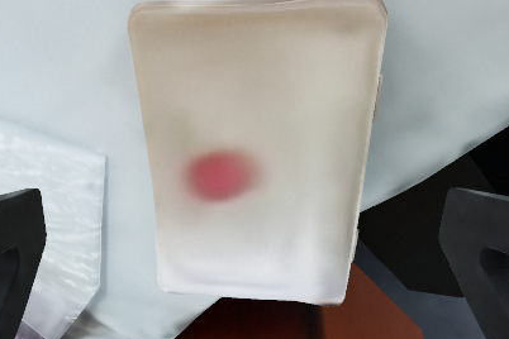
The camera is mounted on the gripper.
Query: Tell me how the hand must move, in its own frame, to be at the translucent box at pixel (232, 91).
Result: 1 millimeter to the left, then 20 millimeters up, then 32 millimeters forward.
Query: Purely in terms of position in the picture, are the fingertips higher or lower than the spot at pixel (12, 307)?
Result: In the picture, the fingertips appear higher than the spot at pixel (12, 307).
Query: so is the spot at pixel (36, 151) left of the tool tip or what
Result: Yes.
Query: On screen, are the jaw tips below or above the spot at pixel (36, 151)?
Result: In the shot, the jaw tips are below the spot at pixel (36, 151).
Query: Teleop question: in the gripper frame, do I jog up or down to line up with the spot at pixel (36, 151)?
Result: To aim directly at the spot at pixel (36, 151), the end effector must shift, in its own frame, down.
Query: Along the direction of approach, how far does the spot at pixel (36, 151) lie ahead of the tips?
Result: 87 millimeters.
